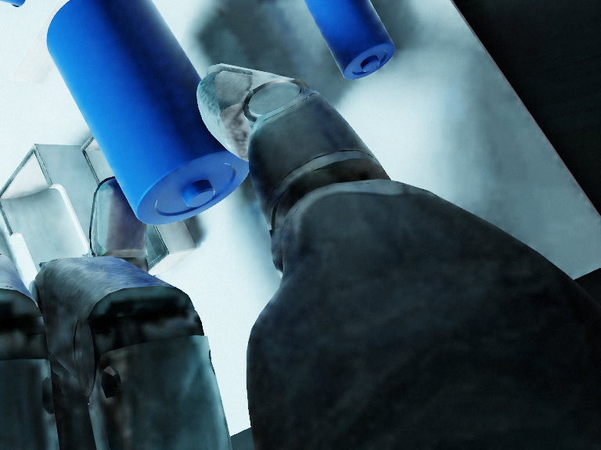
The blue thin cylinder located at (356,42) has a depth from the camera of twelve centimetres.
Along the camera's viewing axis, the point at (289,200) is eight centimetres out.
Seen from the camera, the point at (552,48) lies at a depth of twelve centimetres.
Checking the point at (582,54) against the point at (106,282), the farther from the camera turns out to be the point at (582,54).
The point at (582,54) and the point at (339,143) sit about seven centimetres from each other.
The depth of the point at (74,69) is thirteen centimetres.
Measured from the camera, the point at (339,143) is nine centimetres away.
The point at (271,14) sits fifteen centimetres from the camera.
